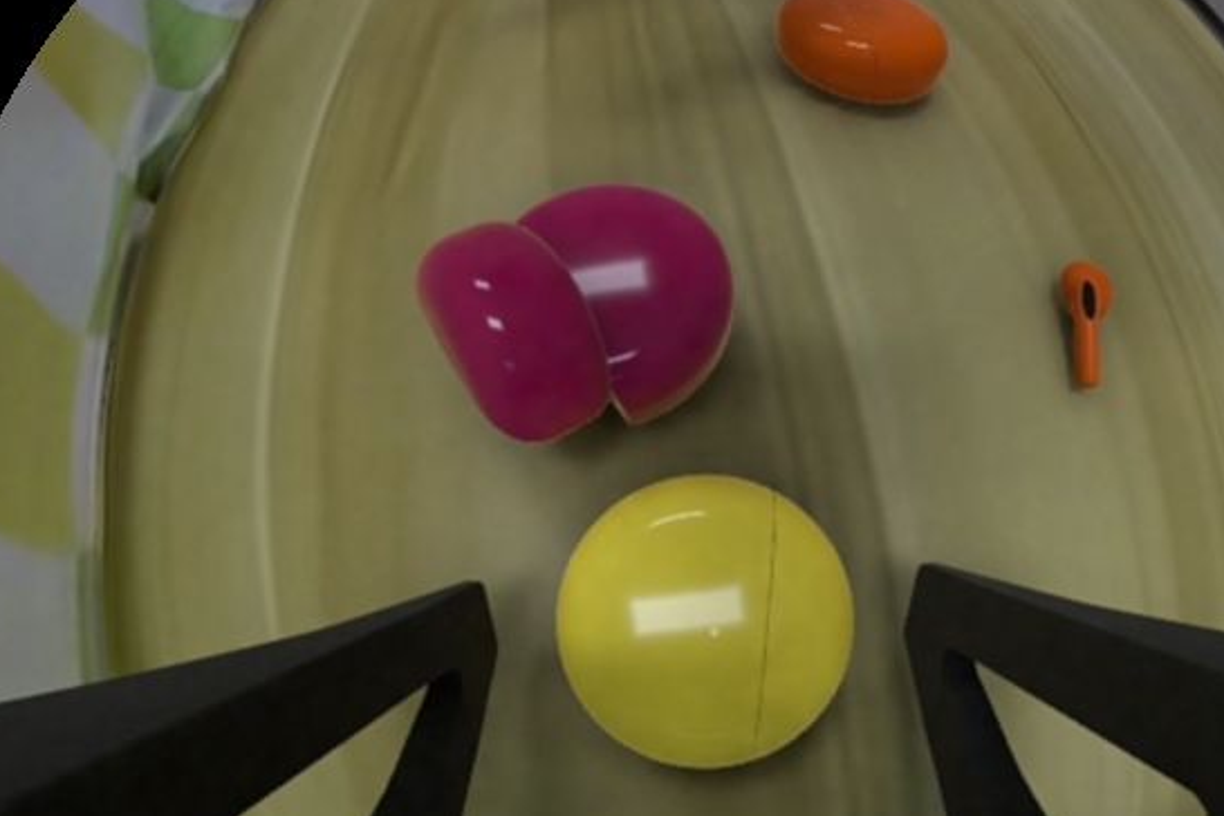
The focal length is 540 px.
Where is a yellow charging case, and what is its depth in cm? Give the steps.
Pixel: (743, 669)
Edges: (600, 725), (809, 516)
Size in pixels = √((809 - 600)² + (725 - 516)²) = 296 px
Actual size ≈ 4.6 cm
Distance from the camera = focal length × actual size / size in pixels = 540 × 4.6 / 296 = 8.4 cm
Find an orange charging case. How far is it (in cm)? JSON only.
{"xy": [882, 48], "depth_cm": 9.8}
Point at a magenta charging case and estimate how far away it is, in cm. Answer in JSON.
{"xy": [563, 321], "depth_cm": 7.4}
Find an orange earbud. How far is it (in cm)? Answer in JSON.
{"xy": [1077, 290], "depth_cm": 10.0}
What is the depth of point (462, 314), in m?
0.07
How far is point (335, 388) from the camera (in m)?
0.11
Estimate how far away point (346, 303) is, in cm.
11.4
